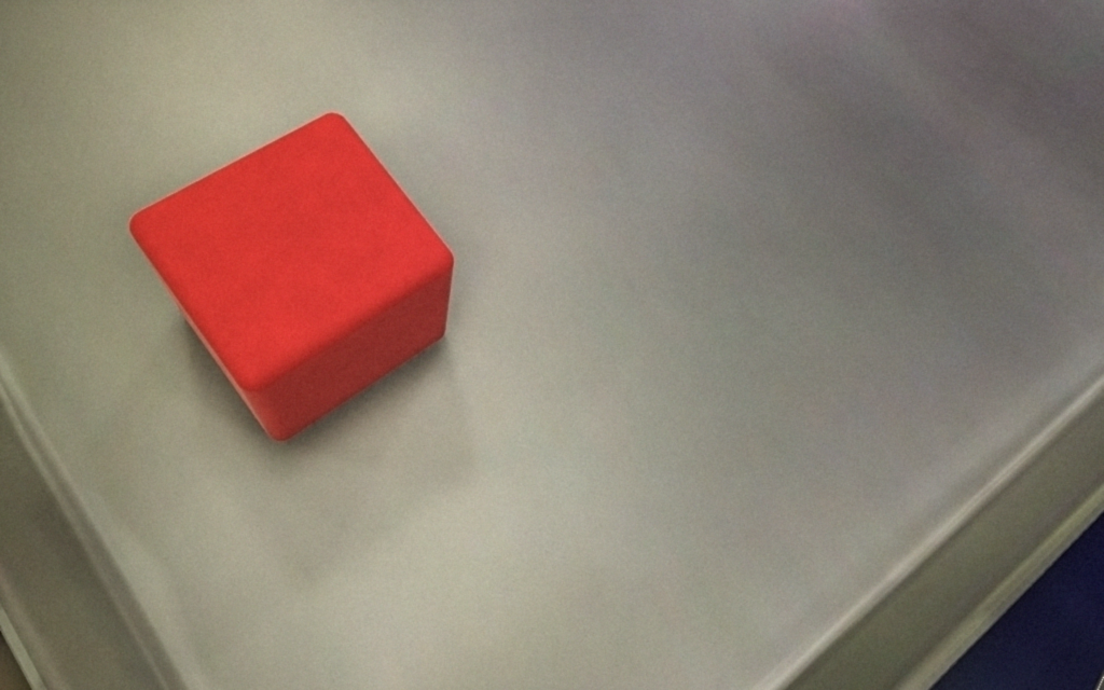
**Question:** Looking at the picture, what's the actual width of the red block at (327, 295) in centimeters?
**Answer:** My estimate is 4.0 centimetres.

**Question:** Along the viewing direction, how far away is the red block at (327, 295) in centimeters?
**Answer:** Maybe 13.3 centimetres.

